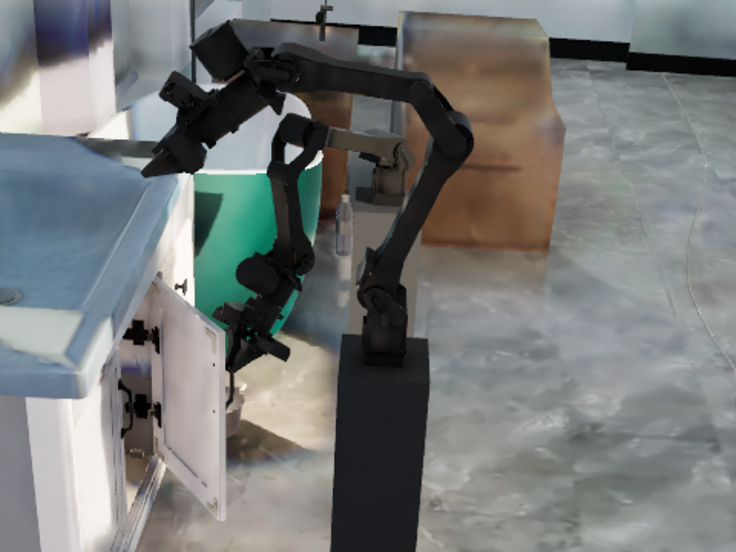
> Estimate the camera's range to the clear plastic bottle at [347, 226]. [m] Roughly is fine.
That's 4.0 m.
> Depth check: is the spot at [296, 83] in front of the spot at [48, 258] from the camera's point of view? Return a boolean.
True
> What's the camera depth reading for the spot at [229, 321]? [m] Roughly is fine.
It's roughly 2.1 m from the lens.
